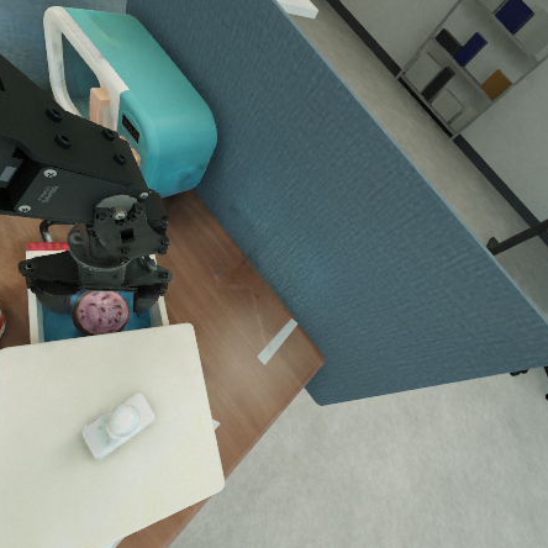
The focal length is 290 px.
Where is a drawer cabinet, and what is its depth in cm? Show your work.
Location: (42, 458)
Edges: (59, 340), (101, 547)
Apparent size = √((101 - 59)² + (547 - 340)²) = 211 px
Actual size ≈ 14.7 cm
Depth = focal length · actual size / apparent size = 290 · 14.7 / 211 = 20.2 cm
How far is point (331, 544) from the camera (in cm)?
97.0
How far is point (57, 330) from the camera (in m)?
0.284
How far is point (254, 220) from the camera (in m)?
0.447
